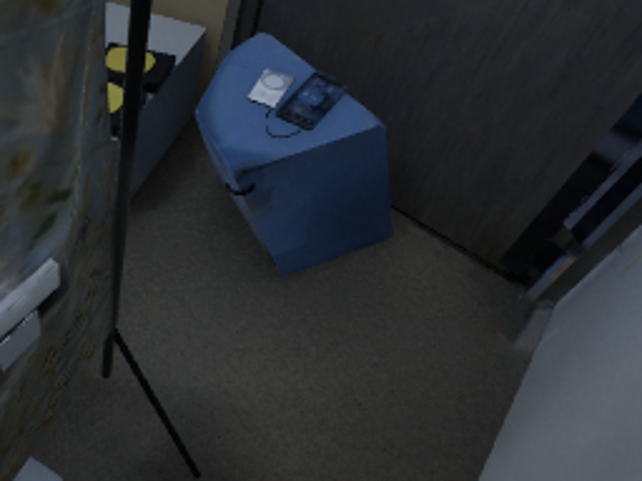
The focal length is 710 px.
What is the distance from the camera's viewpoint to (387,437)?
5.634ft

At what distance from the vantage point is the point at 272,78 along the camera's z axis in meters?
1.695

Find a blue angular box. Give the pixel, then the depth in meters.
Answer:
(309, 179), 1.672 meters

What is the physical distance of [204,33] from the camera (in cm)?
193.9

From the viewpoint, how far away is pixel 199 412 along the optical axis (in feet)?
5.291

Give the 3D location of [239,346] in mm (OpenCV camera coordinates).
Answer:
(-219, 271, 1747)

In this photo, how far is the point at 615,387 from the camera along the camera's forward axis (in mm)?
1330

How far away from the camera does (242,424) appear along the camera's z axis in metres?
1.626

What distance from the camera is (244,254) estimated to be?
192.1 centimetres

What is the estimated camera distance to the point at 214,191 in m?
2.023
